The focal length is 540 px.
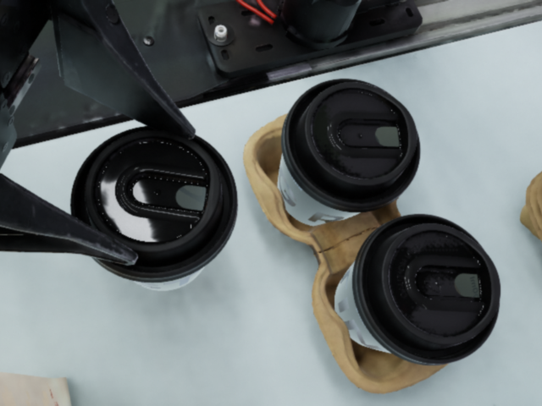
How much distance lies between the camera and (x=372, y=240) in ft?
1.067

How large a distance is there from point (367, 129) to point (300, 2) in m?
0.152

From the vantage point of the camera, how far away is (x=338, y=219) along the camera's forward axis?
1.255ft

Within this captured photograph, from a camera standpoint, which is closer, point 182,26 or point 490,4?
point 182,26

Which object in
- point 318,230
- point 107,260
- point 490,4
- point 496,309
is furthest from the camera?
point 490,4

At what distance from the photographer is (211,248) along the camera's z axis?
285mm

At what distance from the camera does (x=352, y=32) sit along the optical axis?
0.485 meters

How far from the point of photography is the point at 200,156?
292 mm

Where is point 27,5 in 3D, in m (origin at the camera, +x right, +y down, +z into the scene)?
(-0.098, -0.079, 0.216)

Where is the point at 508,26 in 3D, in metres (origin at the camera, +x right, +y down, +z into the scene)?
(0.239, -0.177, 0.551)

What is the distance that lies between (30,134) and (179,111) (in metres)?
0.193

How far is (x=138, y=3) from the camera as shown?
1.539 feet

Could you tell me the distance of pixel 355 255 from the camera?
38.4cm

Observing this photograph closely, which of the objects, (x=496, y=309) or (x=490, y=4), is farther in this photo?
(x=490, y=4)

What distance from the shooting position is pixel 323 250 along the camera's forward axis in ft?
1.273

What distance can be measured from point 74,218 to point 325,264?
190 millimetres

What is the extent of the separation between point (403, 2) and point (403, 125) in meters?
0.217
